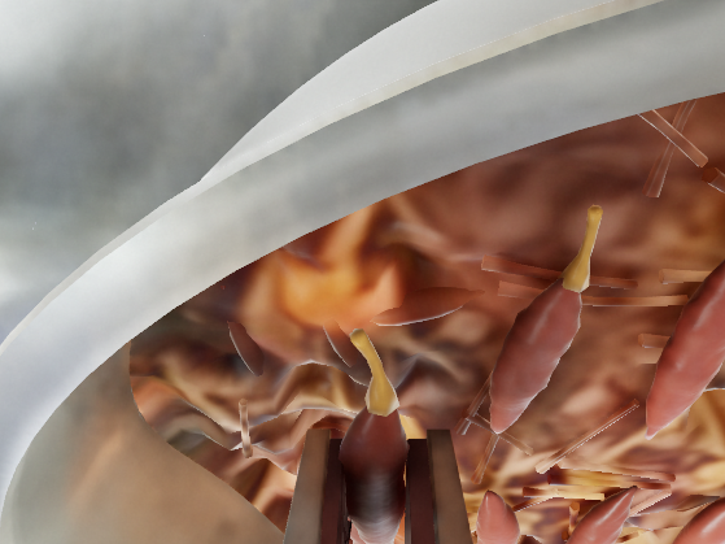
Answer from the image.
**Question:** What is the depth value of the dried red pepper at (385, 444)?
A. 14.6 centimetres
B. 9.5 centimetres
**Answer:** B. 9.5 centimetres

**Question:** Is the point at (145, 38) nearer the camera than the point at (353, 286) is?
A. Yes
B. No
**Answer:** B. No

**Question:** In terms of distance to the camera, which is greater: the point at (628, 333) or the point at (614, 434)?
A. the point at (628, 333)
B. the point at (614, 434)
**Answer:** B. the point at (614, 434)

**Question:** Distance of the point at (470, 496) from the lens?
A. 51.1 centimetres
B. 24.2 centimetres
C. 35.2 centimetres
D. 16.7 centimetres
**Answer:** D. 16.7 centimetres

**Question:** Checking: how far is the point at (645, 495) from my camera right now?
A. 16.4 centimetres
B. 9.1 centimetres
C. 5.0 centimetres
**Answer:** A. 16.4 centimetres

